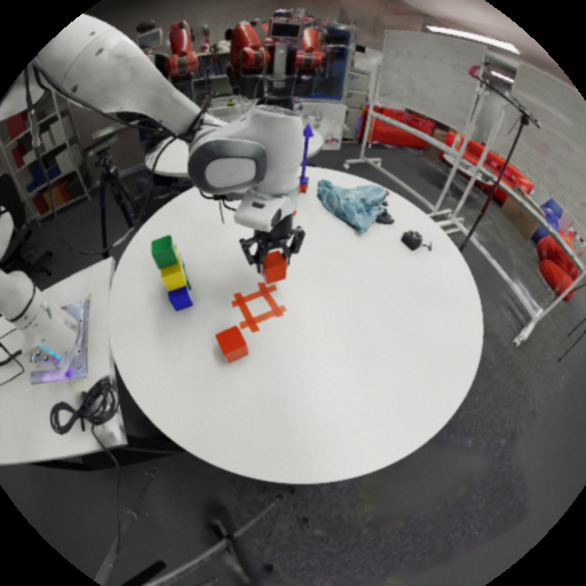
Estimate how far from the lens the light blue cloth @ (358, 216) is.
74.9cm
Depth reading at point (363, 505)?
78.5cm
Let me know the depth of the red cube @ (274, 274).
53.1cm
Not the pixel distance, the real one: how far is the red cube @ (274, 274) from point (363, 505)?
112.9cm
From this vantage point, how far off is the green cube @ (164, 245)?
46.3cm
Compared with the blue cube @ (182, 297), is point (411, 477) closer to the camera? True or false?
false
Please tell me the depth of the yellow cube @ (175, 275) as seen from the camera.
48.7cm
